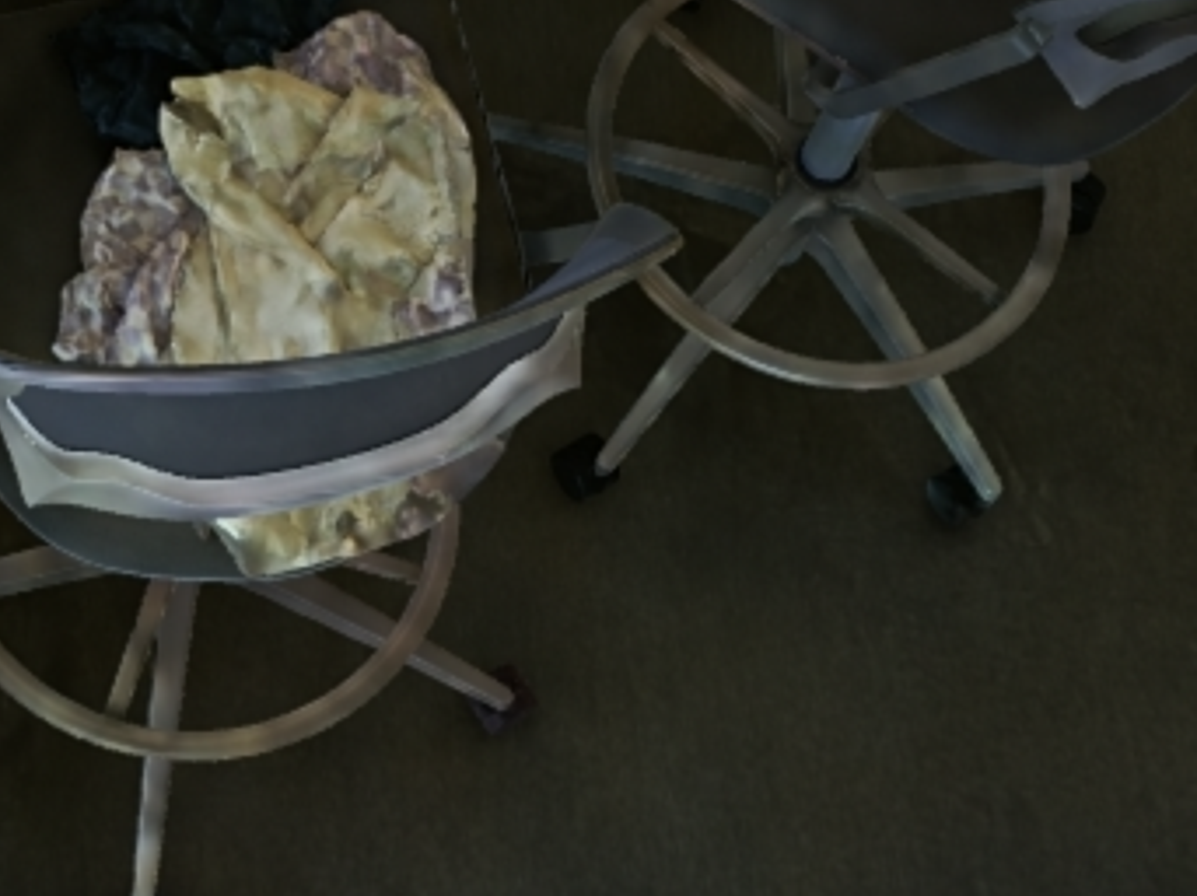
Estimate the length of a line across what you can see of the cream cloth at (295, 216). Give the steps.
Actual size ≈ 22.1 cm
Edges: (196, 215), (475, 218)
Size in the image = √((475 − 196)² + (218 − 215)²) = 279 px
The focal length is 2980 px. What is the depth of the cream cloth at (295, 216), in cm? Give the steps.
Distance = focal length × actual size ÷ size in the image = 2980 × 22.1 ÷ 279 = 236.1 cm
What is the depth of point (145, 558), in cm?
226.3
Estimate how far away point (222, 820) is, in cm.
291.7
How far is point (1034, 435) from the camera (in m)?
3.205
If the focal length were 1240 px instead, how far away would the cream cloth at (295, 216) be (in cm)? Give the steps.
Distance = focal length × actual size ÷ size in the image = 1240 × 22.1 ÷ 279 = 98.2 cm
